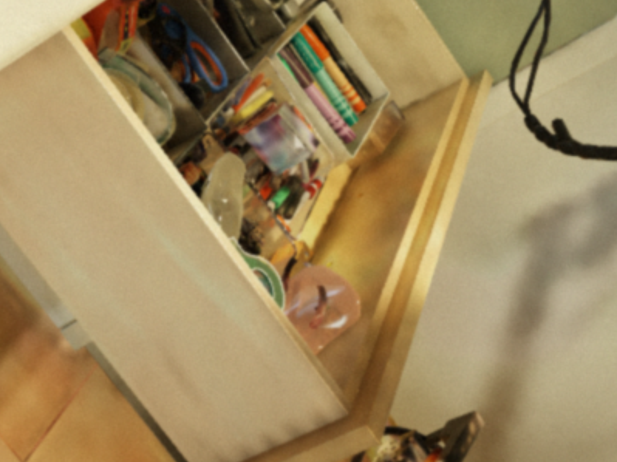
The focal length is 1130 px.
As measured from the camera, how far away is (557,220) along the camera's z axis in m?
1.66

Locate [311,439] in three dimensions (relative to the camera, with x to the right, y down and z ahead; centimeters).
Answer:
(0.2, 16.1, 88.0)

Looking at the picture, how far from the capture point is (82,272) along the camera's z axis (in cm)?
87.8

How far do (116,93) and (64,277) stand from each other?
0.545 feet

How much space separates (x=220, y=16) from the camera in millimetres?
1233

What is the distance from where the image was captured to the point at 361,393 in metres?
0.90

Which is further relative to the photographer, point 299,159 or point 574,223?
point 574,223

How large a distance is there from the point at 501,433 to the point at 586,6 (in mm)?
715

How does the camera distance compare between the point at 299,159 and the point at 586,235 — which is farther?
the point at 586,235

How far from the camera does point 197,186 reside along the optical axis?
107.2 cm

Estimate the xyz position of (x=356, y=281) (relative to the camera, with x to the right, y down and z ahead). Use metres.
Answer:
(0.045, 0.048, 1.085)

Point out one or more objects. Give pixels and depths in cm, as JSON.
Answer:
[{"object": "teal marker", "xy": [339, 104], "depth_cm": 138.2}]

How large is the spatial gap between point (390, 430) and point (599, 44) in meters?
0.68

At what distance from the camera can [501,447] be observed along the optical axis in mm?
1861

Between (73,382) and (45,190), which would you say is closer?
(45,190)

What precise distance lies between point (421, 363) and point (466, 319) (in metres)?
0.12

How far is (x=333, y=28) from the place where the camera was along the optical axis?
1.48 meters

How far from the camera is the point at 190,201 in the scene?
825mm
